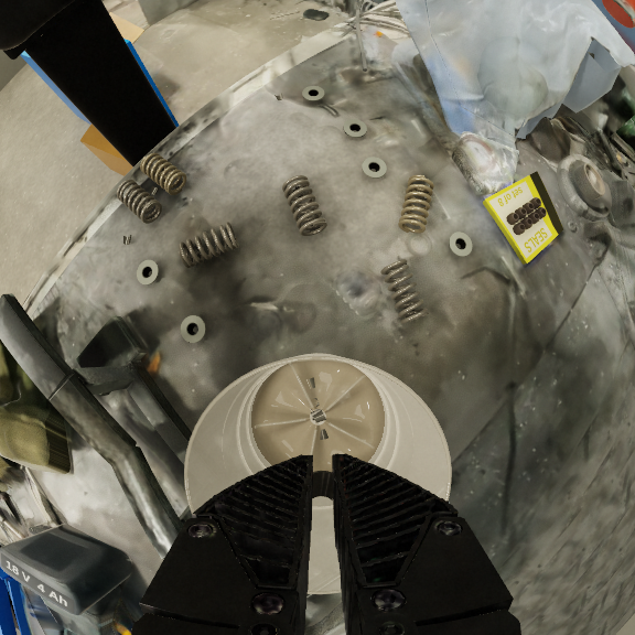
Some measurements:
What lateral and vertical jog brings the TCP onto the line toward the long dark grey bar at (63, 388) in millimeters? Reply in plain English.
Answer:
Depth aside, aligning with the long dark grey bar at (63, 388) needs a move of 172 millimetres left and 11 millimetres up.
What lateral and vertical jog brings the TCP onto the line toward the cordless impact wrench at (67, 580) in millimeters? Reply in plain English.
Answer:
Depth aside, aligning with the cordless impact wrench at (67, 580) needs a move of 234 millimetres left and 185 millimetres down.
How far sideways must you move the gripper to be aligned with the olive green rag at (19, 428) in millimeters? Reply in plain English.
Answer:
Compared with the fingertips, the olive green rag at (19, 428) sits off to the side by 296 millimetres left.
how far till the fingertips are even with the long dark grey bar at (63, 388)
[millimeters] Reply in plain English.
Answer:
Projected onto the approach axis, the distance from the fingertips to the long dark grey bar at (63, 388) comes to 69 millimetres.
If the hand keeps moving straight where it points, how far until the fingertips are level with the cordless impact wrench at (67, 580) in millimeters? Reply in plain English.
Answer:
Along the gripper's pointing direction, the cordless impact wrench at (67, 580) lies ahead of the fingertips by 71 millimetres.
How much more must the gripper move forward for its fingers to be level with the olive green rag at (19, 428) in millimeters? Reply in plain English.
Answer:
The approach depth from the fingertips to the olive green rag at (19, 428) is about 115 millimetres.
